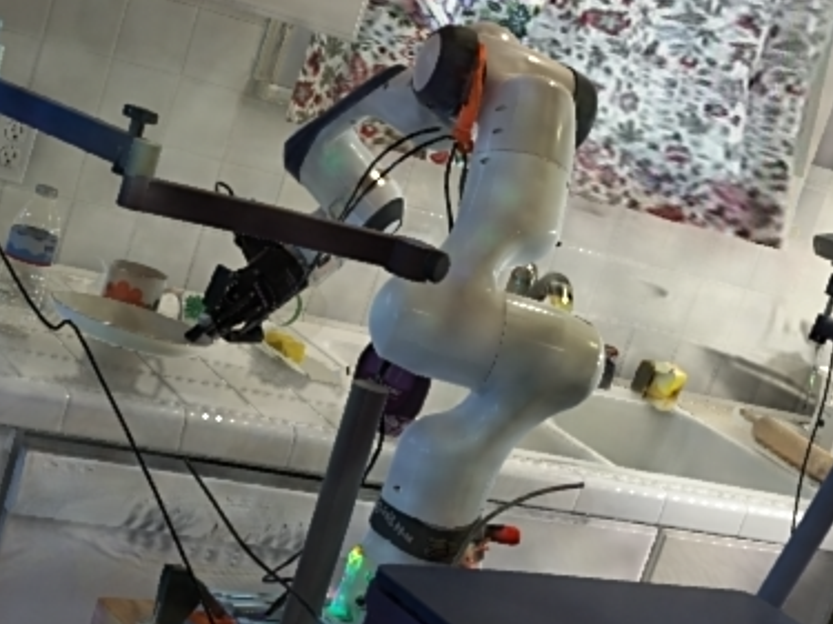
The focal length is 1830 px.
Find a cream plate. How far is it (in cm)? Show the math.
Position in the image: (134, 336)
Endpoints: (51, 301), (204, 352)
Apparent span = sqrt((204 - 51)^2 + (352 - 301)^2) = 161 px
Physical span: about 20.2 cm
Distance from the camera = focal length * physical span / apparent span = 1830 * 20.2 / 161 = 229.6 cm
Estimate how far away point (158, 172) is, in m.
2.834
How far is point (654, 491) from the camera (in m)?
2.657
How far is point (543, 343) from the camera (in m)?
1.885
